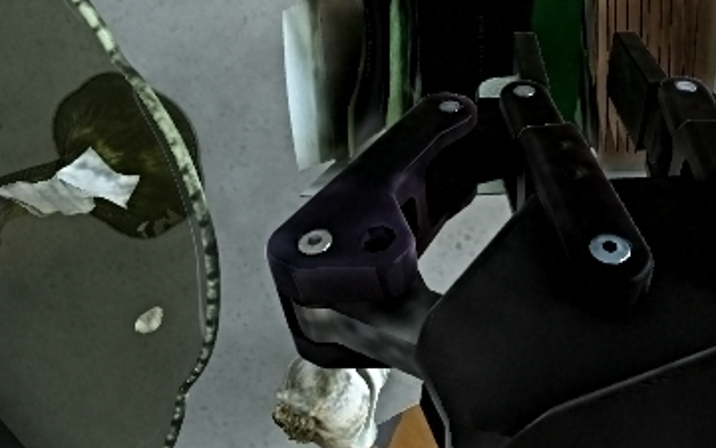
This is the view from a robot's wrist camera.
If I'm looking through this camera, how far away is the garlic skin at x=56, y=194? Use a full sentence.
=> The range from the camera to the garlic skin at x=56, y=194 is 25.4cm.
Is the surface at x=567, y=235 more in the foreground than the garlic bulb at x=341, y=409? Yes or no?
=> yes
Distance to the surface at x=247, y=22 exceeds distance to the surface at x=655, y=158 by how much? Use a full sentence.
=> Along the viewing axis, the surface at x=247, y=22 lies beyond the surface at x=655, y=158 by 20.0cm.
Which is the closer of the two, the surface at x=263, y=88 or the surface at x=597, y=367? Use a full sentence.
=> Of the surface at x=263, y=88 and the surface at x=597, y=367, the one in front from the camera's view is the surface at x=597, y=367.
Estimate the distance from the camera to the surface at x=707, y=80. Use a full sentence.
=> The estimated depth of the surface at x=707, y=80 from the camera is 14.8cm.
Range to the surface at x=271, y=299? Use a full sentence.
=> In camera coordinates, the surface at x=271, y=299 has a depth of 39.3cm.
